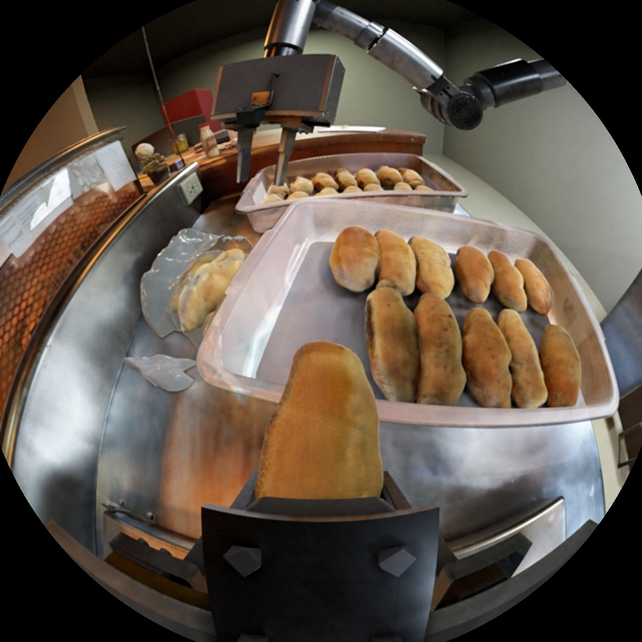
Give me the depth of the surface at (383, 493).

Roughly 8.1 cm.

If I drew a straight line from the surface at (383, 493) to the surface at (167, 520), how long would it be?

~28.5 cm

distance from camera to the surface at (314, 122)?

The camera is 20.4 cm from the surface at (314, 122).

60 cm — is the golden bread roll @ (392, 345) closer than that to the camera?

yes

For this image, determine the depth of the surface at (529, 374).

I'd estimate 19.5 cm.

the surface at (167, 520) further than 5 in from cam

yes

